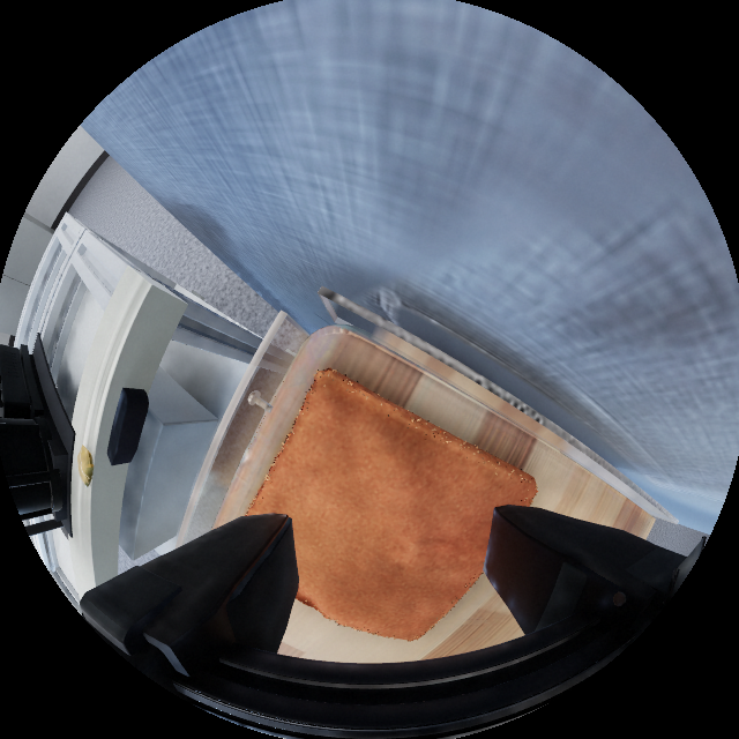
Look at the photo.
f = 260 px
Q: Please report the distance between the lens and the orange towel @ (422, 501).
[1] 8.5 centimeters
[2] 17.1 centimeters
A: 1
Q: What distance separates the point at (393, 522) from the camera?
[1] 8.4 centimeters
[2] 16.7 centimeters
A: 1
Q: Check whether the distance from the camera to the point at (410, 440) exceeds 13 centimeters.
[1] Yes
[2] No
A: 2
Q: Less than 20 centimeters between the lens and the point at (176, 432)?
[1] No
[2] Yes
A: 1
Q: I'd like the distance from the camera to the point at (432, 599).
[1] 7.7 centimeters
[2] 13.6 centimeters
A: 1
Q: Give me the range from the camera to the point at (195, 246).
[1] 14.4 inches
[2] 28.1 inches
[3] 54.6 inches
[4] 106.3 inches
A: 2
